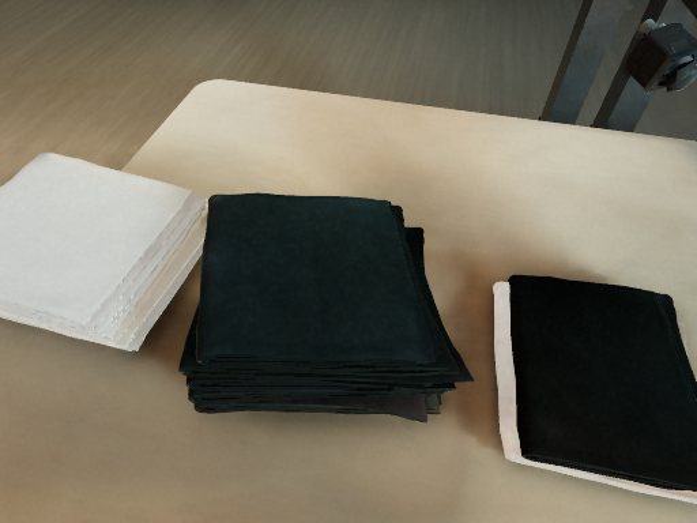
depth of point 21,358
Point 21,358 sits about 374 mm away.

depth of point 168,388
Point 168,388 sits about 359 mm away.

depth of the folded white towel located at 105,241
The folded white towel located at 105,241 sits about 368 mm away.

